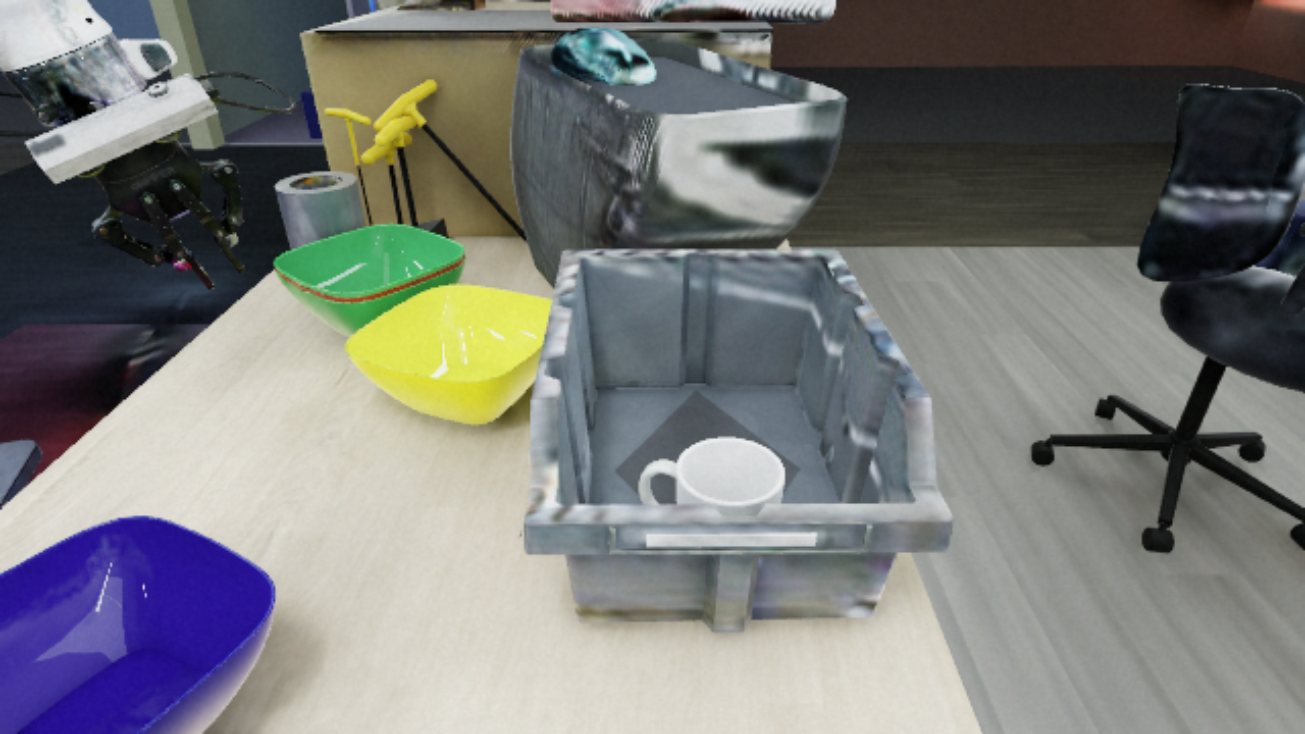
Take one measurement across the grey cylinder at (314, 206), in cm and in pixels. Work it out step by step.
Real size ≈ 10.6 cm
Edge pixels: (281, 216), (360, 194)
Size in the image = √((360 − 281)² + (216 − 194)²) = 82 px
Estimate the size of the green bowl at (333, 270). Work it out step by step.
Real size ≈ 19.8 cm
Edge pixels: (295, 281), (446, 238)
Size in the image = √((446 − 295)² + (281 − 238)²) = 157 px
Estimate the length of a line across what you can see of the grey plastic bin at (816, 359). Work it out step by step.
Real size ≈ 28.1 cm
Edge pixels: (530, 441), (933, 441)
Size in the image = 933 − 530 = 403 px
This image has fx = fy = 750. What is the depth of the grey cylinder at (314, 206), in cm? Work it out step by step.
Depth = focal length × real size / size in the image = 750 × 10.6 / 82 = 97.0 cm
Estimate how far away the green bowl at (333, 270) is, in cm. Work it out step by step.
Depth = focal length × real size / size in the image = 750 × 19.8 / 157 = 94.6 cm
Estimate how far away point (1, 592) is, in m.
0.501
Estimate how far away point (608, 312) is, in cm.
78.0
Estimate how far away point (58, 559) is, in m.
0.527
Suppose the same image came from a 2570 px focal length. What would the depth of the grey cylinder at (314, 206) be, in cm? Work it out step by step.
Depth = focal length × real size / size in the image = 2570 × 10.6 / 82 = 332.2 cm
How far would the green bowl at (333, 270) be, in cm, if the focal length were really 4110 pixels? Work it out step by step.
Depth = focal length × real size / size in the image = 4110 × 19.8 / 157 = 518.3 cm
